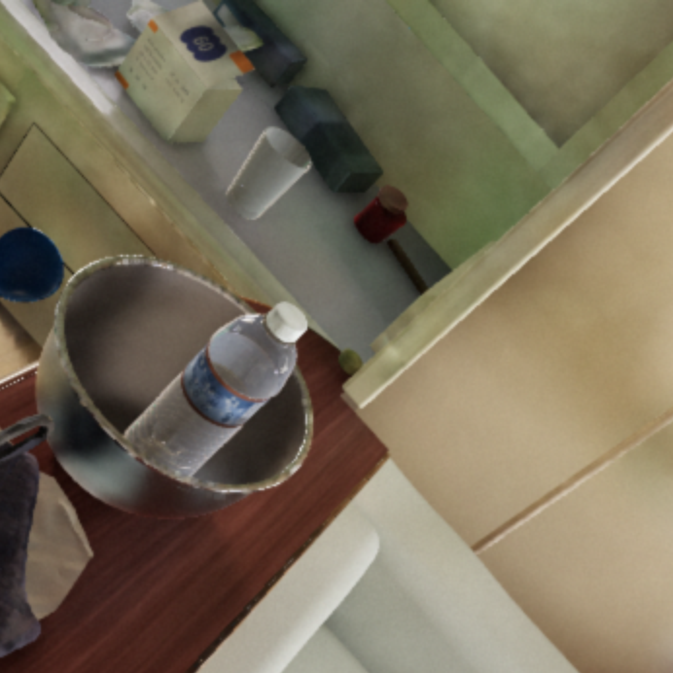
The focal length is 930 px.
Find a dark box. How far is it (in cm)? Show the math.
Position in the image: (316, 129)
Opposite edges: (290, 85), (365, 192)
Apparent size = √((365 - 290)² + (192 - 85)²) = 131 px
Real size ≈ 22.3 cm
Depth = focal length · real size / apparent size = 930 · 22.3 / 131 = 158.3 cm
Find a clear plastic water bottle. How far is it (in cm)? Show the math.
Position in the image: (218, 372)
Opposite edges: (188, 365), (244, 421)
Apparent size = √((244 - 188)² + (421 - 365)²) = 79 px
Real size ≈ 5.9 cm
Depth = focal length · real size / apparent size = 930 · 5.9 / 79 = 69.5 cm
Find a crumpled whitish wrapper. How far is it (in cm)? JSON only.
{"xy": [70, 37], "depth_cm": 135.0}
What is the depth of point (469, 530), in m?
2.12
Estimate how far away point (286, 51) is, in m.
1.69
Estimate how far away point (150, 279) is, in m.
0.75
